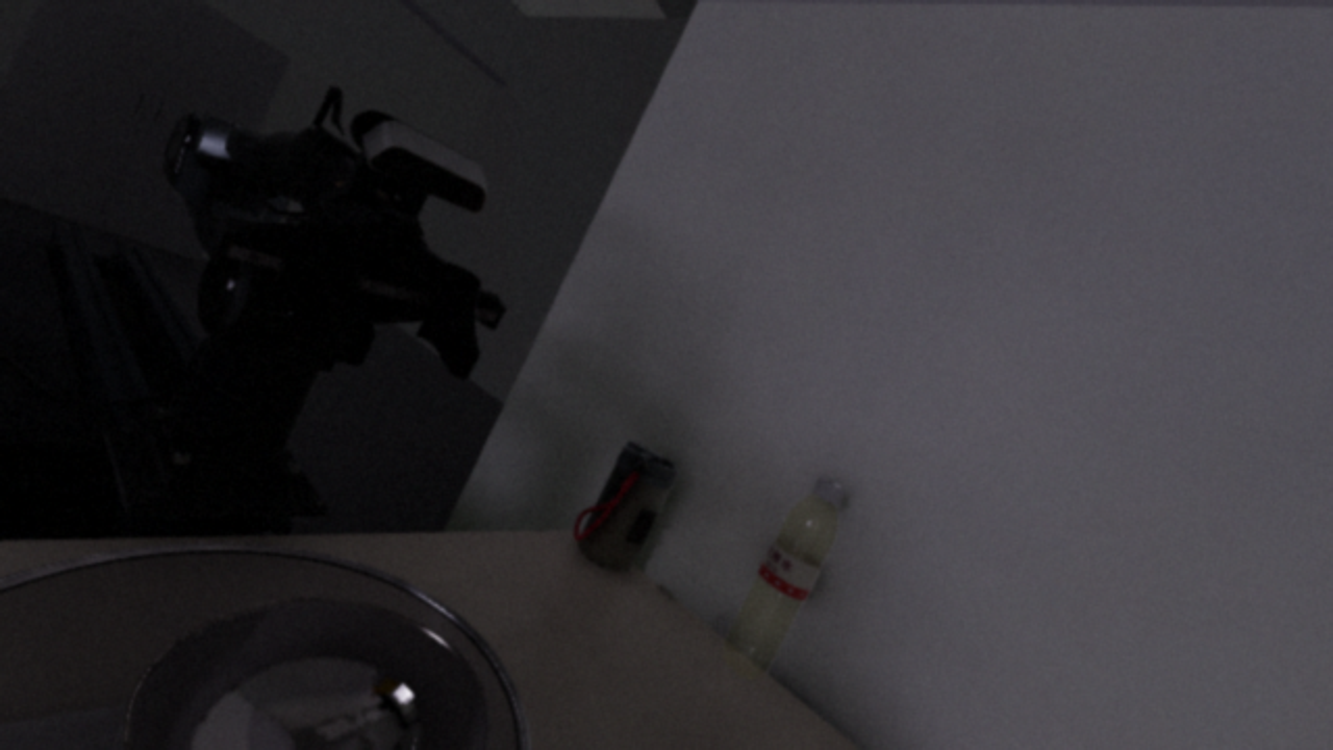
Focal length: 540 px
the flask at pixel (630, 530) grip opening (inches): 3
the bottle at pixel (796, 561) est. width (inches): 2
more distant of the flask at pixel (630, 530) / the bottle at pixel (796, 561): flask
